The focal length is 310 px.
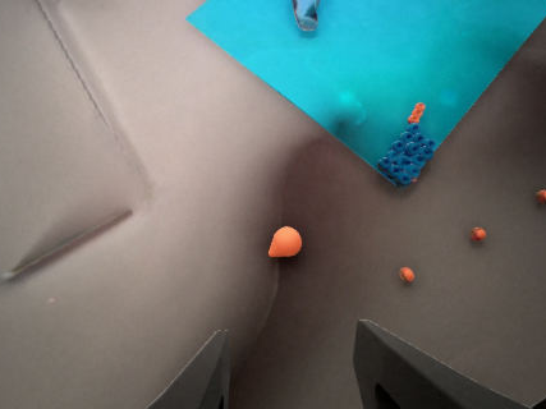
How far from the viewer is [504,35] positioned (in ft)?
0.58

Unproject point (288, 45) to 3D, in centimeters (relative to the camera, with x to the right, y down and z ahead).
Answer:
(0.8, -8.7, 17.0)

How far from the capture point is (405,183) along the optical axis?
5.81 inches

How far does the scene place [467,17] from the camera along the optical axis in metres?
0.18

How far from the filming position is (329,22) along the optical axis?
175mm

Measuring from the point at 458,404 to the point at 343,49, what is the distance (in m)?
0.17

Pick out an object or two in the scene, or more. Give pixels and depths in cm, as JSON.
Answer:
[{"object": "dark blue beads", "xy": [411, 137], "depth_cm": 15.5}]

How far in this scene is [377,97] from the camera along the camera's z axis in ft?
0.54

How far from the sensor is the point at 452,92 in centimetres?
16.7

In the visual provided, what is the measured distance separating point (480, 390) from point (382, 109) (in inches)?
5.57

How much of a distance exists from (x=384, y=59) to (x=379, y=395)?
6.36 inches

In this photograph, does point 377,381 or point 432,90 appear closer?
point 377,381

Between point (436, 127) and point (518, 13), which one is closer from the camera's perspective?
point (436, 127)

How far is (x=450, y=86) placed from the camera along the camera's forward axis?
168 mm

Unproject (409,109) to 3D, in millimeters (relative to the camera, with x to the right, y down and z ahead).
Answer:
(70, -49, 163)

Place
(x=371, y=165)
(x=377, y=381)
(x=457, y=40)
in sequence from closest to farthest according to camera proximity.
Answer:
1. (x=377, y=381)
2. (x=371, y=165)
3. (x=457, y=40)

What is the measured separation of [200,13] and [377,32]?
0.10m

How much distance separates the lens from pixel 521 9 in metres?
0.18
